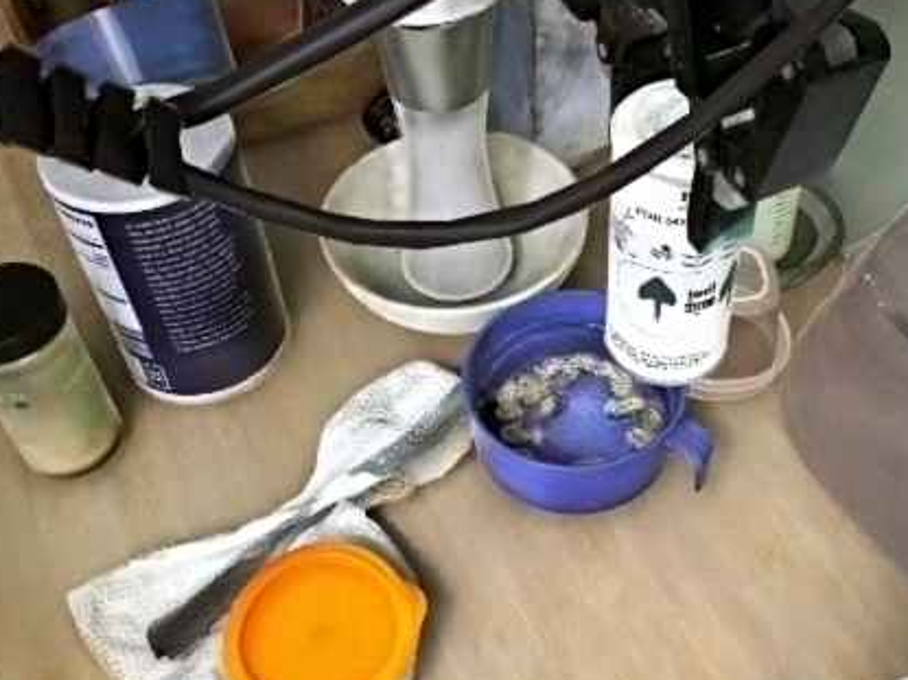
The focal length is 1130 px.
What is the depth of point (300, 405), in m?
0.580
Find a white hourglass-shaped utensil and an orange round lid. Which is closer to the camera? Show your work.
White hourglass-shaped utensil: at (425, 95), depth ≈ 51.8 cm
Orange round lid: at (309, 622), depth ≈ 46.8 cm
Compare the depths: 46.8 < 51.8
Closer to the camera: orange round lid
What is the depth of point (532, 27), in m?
0.612
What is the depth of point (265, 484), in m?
0.548
